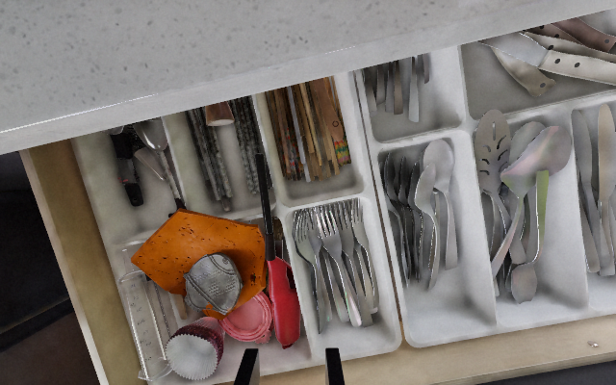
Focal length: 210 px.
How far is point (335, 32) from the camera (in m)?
0.144
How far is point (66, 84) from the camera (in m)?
0.152
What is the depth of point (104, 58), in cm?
14.9
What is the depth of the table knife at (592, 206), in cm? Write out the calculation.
Actual size ≈ 22.9 cm
Edges: (576, 109), (602, 266)
Apparent size = sqrt((602 - 576)^2 + (266 - 109)^2) = 159 px
Depth = focal length * actual size / apparent size = 210 * 22.9 / 159 = 30.2 cm
